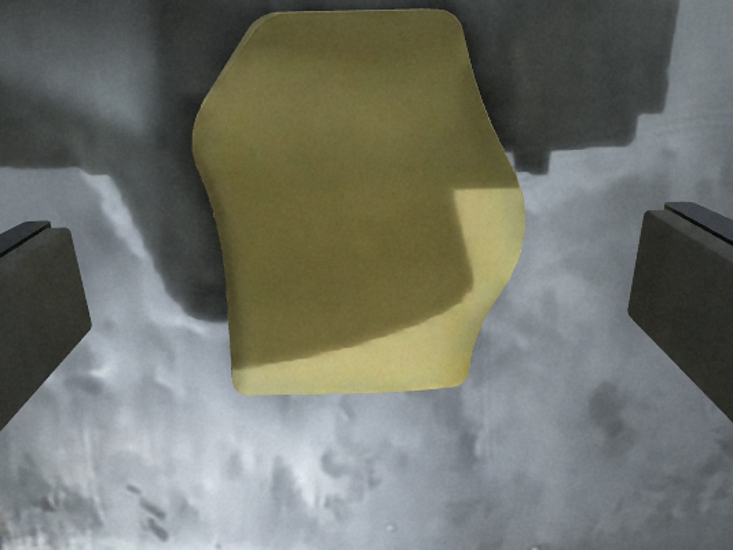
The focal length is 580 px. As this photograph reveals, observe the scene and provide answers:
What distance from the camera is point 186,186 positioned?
0.141 meters

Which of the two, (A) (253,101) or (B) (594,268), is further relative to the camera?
(B) (594,268)

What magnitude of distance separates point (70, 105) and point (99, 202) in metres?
0.024

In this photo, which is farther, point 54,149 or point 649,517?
point 649,517

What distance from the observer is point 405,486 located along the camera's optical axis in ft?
0.588

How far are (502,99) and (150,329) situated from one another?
108 millimetres

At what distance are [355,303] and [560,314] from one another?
0.060 metres

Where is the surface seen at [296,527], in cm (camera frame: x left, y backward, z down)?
(2.3, -18.5, 8.1)

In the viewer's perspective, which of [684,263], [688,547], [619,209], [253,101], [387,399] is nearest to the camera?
[684,263]

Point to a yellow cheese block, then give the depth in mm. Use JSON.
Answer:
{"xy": [325, 138], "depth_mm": 120}

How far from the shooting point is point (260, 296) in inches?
5.21

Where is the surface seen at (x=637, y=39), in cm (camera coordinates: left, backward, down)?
(-6.0, -13.1, -5.2)

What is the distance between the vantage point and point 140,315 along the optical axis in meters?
0.155

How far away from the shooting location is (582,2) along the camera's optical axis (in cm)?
12.8

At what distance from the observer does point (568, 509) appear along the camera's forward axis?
0.184 m

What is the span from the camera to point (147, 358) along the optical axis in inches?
6.29

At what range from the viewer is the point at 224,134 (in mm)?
119

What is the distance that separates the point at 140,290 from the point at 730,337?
0.433 feet
